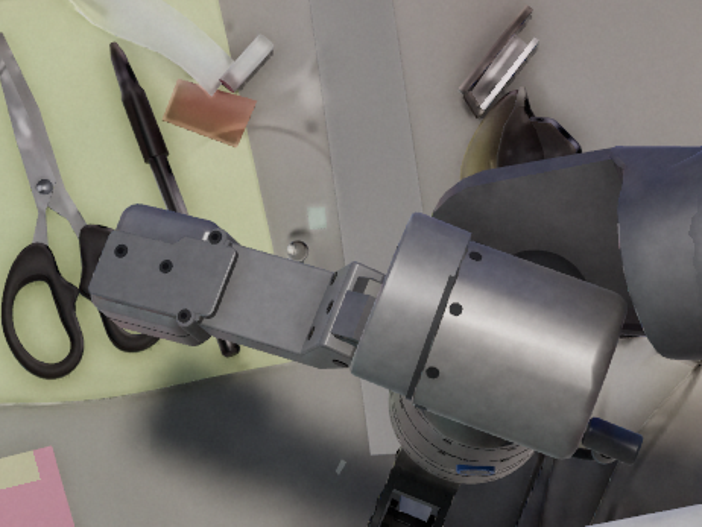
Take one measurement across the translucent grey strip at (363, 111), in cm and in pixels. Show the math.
Physical span ≈ 3.4 cm
Opposite edges: (325, 117), (407, 106)
Span in pixels = sqrt((407 - 325)^2 + (117 - 106)^2) = 83 px
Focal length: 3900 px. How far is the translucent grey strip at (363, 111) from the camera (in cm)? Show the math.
Depth = focal length * physical span / span in pixels = 3900 * 3.4 / 83 = 159.8 cm
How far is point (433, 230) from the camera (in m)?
1.256
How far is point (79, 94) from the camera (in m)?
1.589
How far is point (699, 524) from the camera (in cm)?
79.8
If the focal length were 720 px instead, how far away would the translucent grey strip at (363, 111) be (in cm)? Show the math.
Depth = focal length * physical span / span in pixels = 720 * 3.4 / 83 = 29.5 cm
